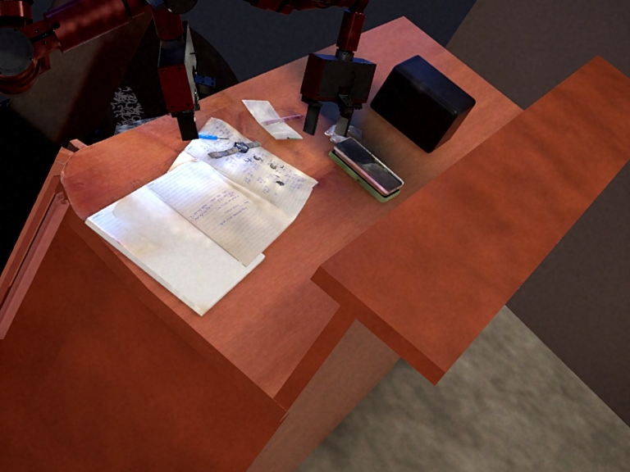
[request] The green container at (357, 176) and the open notebook at (204, 190): which is further from the camera? Answer in JSON.
[reply] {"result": "green container"}
[request] Q: distance between the black box at (415, 109) and the white rectangular packet at (259, 110)? Answer in m. Answer in JSON.
[reply] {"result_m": 0.41}
[request] How far does the camera sit from the smartphone at (387, 183)? Answer in m. Answer in JSON.
[reply] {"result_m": 2.38}
